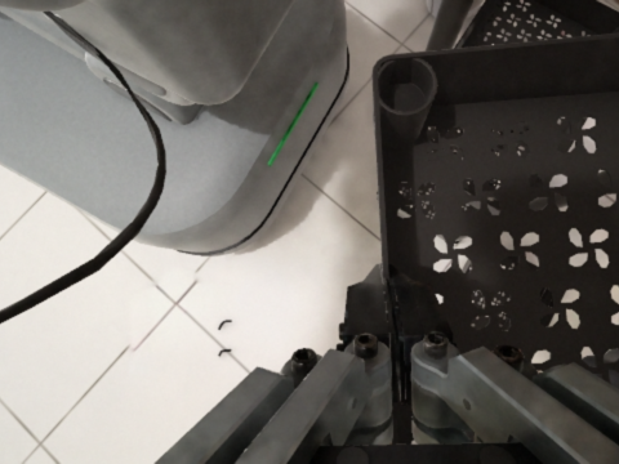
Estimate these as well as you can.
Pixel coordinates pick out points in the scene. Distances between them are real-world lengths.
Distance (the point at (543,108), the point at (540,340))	0.101 m
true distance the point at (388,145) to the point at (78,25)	0.265 m
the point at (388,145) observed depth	0.143 m
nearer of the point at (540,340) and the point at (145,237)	The point at (540,340)
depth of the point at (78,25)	0.262 m
